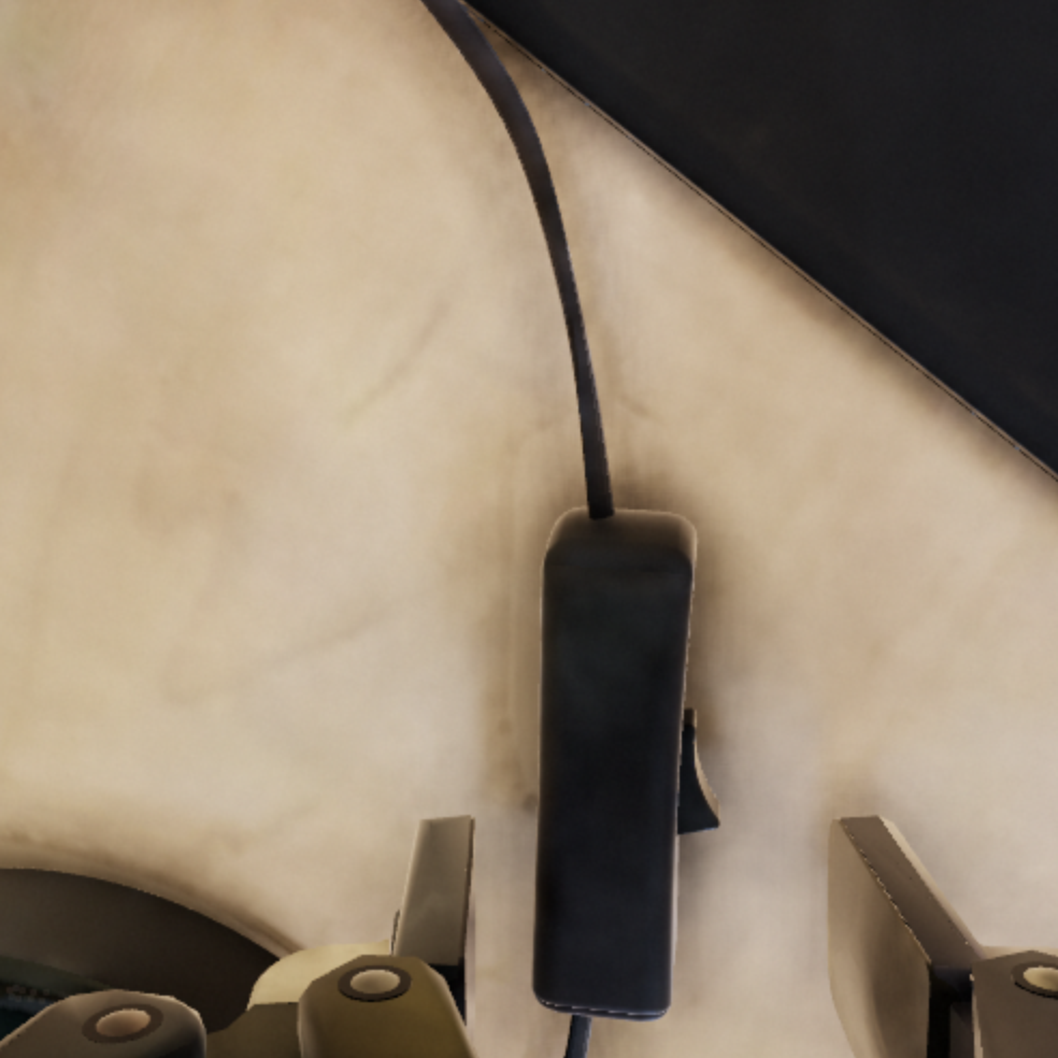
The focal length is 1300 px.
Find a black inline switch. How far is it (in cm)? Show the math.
Pixel: (594, 942)
Endpoints: (622, 1019), (634, 509)
Size in the image = sqrt((634 - 622)^2 + (1019 - 509)^2) = 510 px
Real size ≈ 5.8 cm
Depth = focal length * real size / size in the image = 1300 * 5.8 / 510 = 14.8 cm
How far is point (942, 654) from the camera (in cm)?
15.1
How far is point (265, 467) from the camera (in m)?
0.159
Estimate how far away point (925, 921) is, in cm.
12.1
